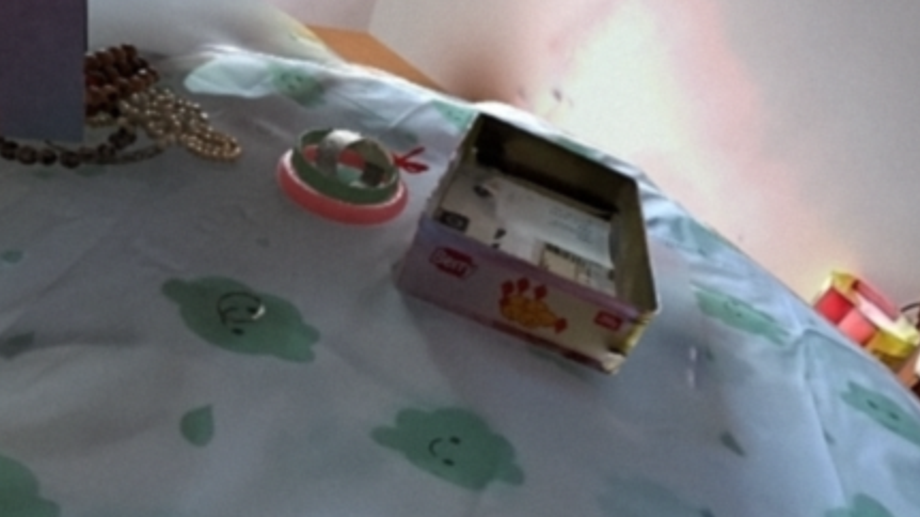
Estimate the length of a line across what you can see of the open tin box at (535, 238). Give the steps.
Physical size: about 15.8 cm
Endpoints: (429, 196), (657, 288)
Apparent size = sqrt((657 - 429)^2 + (288 - 196)^2) = 246 px
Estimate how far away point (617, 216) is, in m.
0.52
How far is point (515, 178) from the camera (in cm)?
52.3
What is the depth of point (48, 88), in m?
0.18
